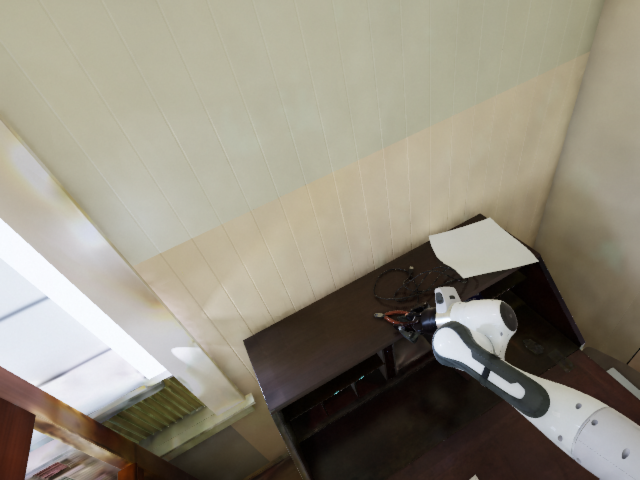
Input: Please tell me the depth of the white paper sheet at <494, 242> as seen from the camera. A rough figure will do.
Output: 1.3 metres
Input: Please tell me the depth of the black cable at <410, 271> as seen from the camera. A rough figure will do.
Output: 1.2 metres
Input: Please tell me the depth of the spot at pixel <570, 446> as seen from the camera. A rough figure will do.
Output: 0.6 metres
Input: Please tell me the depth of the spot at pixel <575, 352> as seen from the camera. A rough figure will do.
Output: 1.2 metres
